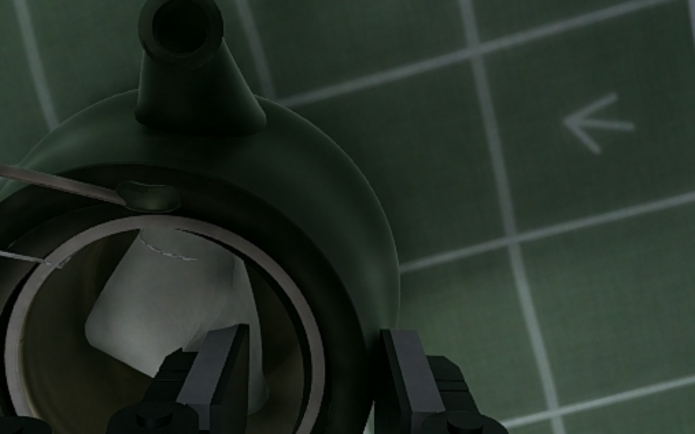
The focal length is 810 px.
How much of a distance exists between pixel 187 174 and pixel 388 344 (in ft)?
0.152

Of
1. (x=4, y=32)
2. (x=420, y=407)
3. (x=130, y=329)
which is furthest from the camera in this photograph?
(x=4, y=32)

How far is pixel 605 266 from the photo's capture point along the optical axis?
196 millimetres

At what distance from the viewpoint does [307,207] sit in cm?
14.2

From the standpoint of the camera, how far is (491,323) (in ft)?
0.656

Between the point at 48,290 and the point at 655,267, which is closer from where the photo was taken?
the point at 48,290

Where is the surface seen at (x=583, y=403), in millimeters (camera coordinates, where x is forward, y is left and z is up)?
(205, -59, -47)

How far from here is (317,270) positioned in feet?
0.437

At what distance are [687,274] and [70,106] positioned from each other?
0.499 ft

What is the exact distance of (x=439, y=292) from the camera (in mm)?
198

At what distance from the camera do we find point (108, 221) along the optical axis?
0.448 ft

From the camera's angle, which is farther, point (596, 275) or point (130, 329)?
point (596, 275)

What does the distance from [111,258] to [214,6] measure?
0.075 m

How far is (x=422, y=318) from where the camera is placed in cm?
20.0

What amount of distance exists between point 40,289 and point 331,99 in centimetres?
7.8

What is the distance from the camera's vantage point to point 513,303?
19.8cm

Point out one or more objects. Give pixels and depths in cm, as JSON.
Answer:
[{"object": "black kettle", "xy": [122, 158], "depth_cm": 13.3}]

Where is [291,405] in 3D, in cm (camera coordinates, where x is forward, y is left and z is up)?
(16.0, 1.1, -3.7)
